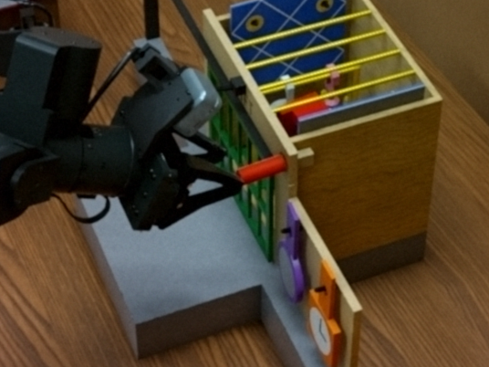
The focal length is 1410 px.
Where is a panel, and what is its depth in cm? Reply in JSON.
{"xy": [338, 116], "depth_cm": 125.3}
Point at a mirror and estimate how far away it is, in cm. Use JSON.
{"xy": [284, 255], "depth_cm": 127.3}
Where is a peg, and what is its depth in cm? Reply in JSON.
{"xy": [275, 166], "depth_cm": 123.8}
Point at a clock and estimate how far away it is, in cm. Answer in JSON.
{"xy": [320, 314], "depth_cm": 121.4}
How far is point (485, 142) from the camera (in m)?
1.573
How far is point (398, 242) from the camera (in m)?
1.397
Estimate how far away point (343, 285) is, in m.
1.189
